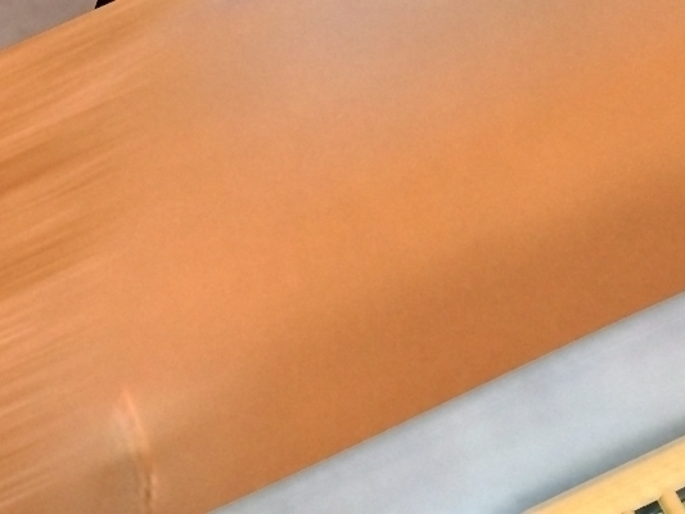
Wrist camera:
Question: Work out how far point column 540, row 405 is from the camera's viewpoint.
1) 10.2 cm
2) 17.0 cm
3) 6.1 cm
Answer: 2

Question: Distance of point column 562, row 393 relative to point column 480, row 483?
1) 2.3 cm
2) 4.8 cm
Answer: 1

Question: More than 13 cm between the camera and point column 339, row 488?
1) Yes
2) No
Answer: 1

Question: depth of point column 546, row 384
1) 35.3 cm
2) 4.0 cm
3) 17.1 cm
4) 8.3 cm
Answer: 3

Question: Give the depth of point column 478, row 483 relative to the camera.
1) 50.5 cm
2) 29.1 cm
3) 16.8 cm
Answer: 3

Question: the depth at point column 480, row 483?
1) 29.6 cm
2) 52.0 cm
3) 16.8 cm
4) 91.6 cm
Answer: 3

Question: Depth to point column 495, row 461, please.
1) 49.3 cm
2) 24.1 cm
3) 16.9 cm
4) 34.5 cm
Answer: 3

Question: Q: distance between point column 478, row 483 and point column 546, row 384?
1) 2.3 cm
2) 1.1 cm
Answer: 1

